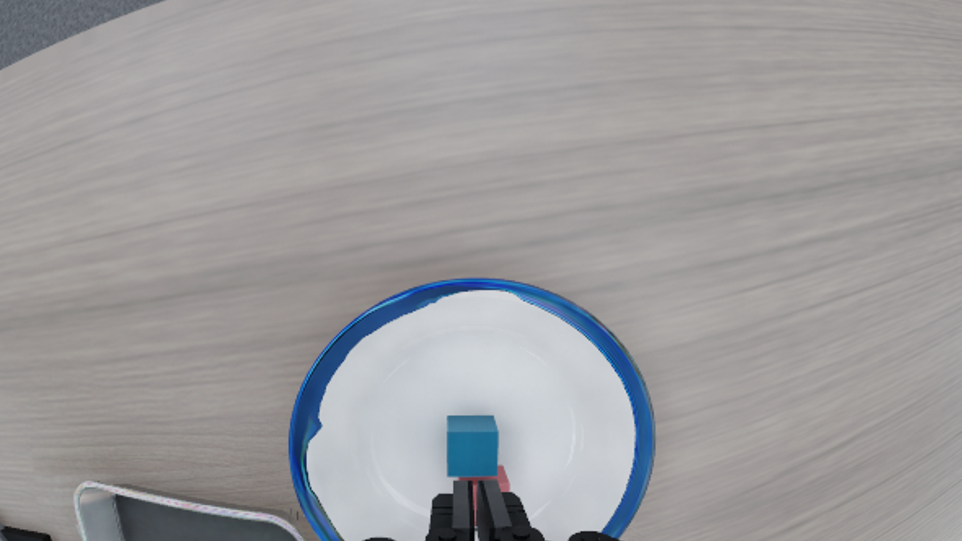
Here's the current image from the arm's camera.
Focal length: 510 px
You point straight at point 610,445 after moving 5.9cm right and 0.9cm up.
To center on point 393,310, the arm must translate left.
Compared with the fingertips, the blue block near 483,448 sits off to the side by 0.5cm right.
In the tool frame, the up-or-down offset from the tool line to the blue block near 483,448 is 1.3cm up.
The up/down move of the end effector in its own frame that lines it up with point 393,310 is 6.9cm up.
